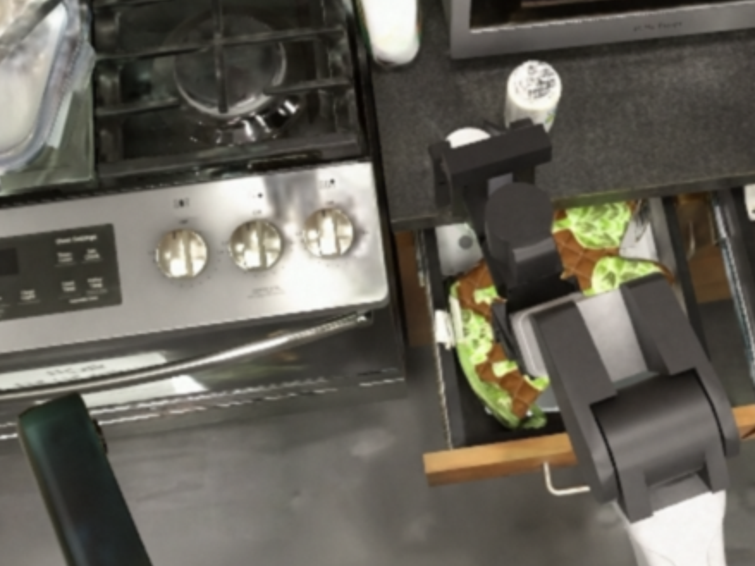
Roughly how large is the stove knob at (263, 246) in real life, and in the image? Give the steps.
Real size: about 5.2 cm
Opposite edges: (229, 246), (285, 246)
Size in the image = 285 - 229 = 56 px
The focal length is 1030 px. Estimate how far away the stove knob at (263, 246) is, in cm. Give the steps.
Depth = focal length * real size / size in the image = 1030 * 5.2 / 56 = 95.6 cm
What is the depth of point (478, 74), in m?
1.120
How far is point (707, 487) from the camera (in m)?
0.632
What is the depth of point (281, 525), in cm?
176.4
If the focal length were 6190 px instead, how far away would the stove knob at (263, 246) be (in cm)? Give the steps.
Depth = focal length * real size / size in the image = 6190 * 5.2 / 56 = 574.8 cm
